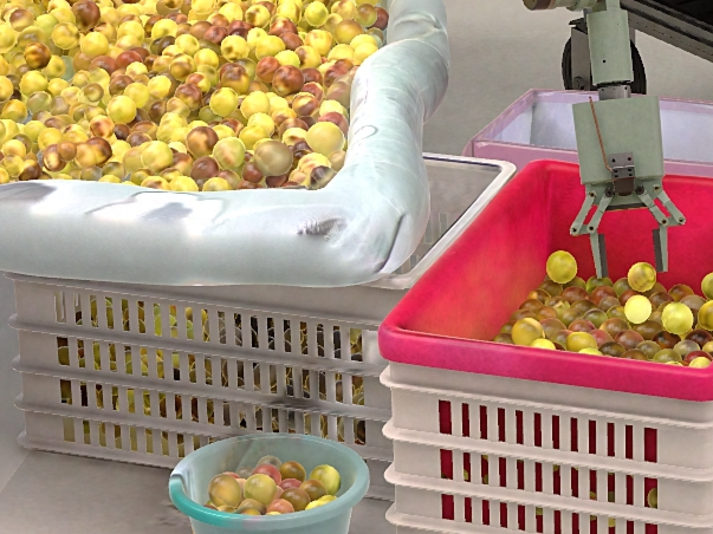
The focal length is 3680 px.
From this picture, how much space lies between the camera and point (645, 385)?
3811 millimetres

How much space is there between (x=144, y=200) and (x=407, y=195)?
0.963 feet

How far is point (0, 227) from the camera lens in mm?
4039

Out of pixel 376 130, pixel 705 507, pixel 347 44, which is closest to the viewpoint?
pixel 705 507

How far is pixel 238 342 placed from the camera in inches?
169.98

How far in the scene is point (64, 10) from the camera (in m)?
4.602

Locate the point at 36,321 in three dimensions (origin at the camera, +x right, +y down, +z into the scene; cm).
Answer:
(-37.2, 6.4, 426.1)

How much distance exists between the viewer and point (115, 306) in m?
4.212

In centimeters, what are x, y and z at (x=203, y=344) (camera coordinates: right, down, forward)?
(-17.4, 8.8, 418.7)

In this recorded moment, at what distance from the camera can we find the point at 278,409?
4183 mm

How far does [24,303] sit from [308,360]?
356 mm

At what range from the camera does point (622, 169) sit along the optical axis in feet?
13.757

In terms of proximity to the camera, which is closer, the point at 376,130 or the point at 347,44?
the point at 376,130

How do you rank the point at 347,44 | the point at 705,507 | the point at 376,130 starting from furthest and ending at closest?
1. the point at 347,44
2. the point at 376,130
3. the point at 705,507

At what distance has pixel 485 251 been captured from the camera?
4.159 metres

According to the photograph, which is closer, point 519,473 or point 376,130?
point 519,473

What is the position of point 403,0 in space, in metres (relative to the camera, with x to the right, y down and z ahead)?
(0.060, -0.340, 4.682)

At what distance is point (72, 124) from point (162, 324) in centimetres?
33.0

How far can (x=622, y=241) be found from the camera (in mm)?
4337

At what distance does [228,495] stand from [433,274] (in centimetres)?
33.0

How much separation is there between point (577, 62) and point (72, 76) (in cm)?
88.4

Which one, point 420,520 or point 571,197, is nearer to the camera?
point 420,520

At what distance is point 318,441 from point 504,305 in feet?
1.009
